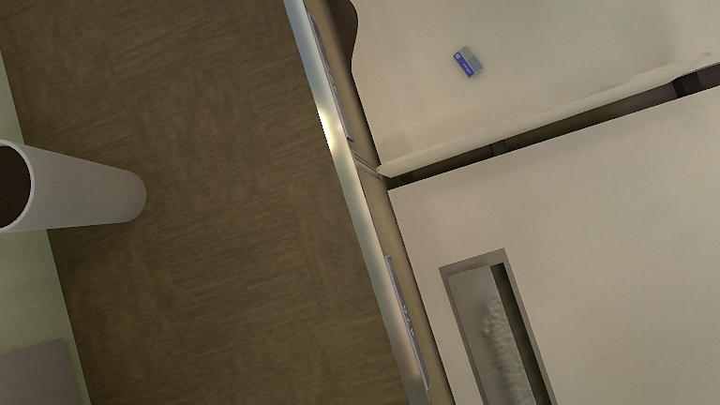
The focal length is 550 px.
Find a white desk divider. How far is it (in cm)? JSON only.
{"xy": [585, 103], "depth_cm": 92.7}
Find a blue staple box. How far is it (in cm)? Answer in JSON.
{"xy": [467, 58], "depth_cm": 107.4}
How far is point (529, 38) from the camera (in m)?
1.066
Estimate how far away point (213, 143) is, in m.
1.998
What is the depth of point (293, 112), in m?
1.943
